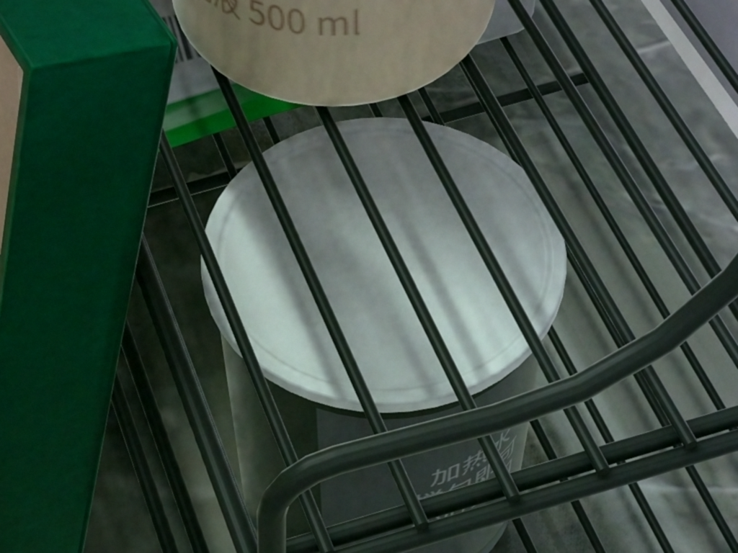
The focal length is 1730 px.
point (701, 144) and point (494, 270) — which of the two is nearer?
point (494, 270)

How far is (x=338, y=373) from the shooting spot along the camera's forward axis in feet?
1.263

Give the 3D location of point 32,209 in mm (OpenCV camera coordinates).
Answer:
(-62, -12, 321)

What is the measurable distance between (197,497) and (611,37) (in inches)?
9.14

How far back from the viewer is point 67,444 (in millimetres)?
383

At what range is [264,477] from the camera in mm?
437

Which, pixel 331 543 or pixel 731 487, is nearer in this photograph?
pixel 331 543

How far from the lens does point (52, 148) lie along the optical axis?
12.27 inches

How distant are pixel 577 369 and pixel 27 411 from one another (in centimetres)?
21.1

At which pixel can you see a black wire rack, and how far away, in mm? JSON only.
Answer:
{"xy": [574, 388], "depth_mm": 309}

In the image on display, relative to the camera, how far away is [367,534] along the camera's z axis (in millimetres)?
333

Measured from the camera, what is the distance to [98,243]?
0.338 m

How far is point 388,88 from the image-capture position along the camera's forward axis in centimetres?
38.9

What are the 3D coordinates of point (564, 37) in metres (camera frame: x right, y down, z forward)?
(0.067, -0.082, 0.591)

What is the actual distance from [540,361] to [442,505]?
3.9 centimetres

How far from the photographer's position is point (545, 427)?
515 mm

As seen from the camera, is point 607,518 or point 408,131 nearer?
point 408,131

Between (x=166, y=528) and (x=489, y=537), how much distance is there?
0.089 meters
